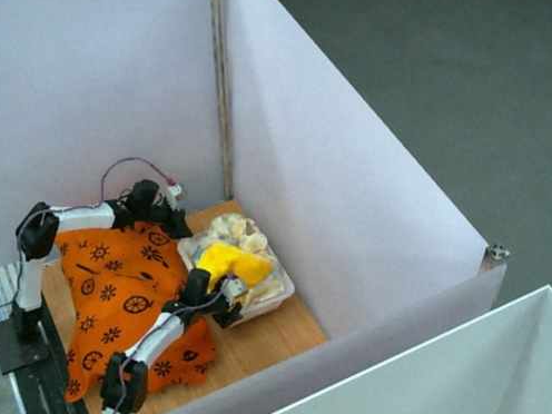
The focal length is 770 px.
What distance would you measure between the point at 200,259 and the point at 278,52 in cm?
72.9

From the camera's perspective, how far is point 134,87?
7.436ft

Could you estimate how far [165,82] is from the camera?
90.87 inches

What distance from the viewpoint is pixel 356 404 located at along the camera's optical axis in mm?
1183

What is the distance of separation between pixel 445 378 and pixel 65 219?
1174mm

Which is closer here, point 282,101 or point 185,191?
point 282,101

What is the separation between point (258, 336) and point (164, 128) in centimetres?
70.9

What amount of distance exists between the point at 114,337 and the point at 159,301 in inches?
6.37

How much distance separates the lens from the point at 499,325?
123.8 centimetres

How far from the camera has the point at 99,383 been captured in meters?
2.20

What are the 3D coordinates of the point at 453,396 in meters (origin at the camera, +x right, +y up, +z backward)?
(0.312, -0.334, -1.355)

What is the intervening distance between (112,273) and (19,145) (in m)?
0.45

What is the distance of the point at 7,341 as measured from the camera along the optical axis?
228.4 centimetres

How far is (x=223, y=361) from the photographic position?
2.25m

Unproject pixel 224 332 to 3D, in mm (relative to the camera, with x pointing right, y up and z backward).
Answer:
(-154, -374, -2319)

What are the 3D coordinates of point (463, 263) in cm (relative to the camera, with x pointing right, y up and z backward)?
(35.2, -10.6, -144.5)

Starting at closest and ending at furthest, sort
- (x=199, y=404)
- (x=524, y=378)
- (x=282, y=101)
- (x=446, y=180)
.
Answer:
(x=199, y=404), (x=524, y=378), (x=282, y=101), (x=446, y=180)

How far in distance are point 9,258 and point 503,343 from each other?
1723 millimetres

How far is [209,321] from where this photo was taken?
2347mm

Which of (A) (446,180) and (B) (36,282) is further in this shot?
(A) (446,180)

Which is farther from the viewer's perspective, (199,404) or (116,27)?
(116,27)

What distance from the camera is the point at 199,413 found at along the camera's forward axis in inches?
45.84

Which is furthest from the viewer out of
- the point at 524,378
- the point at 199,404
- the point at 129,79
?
the point at 129,79
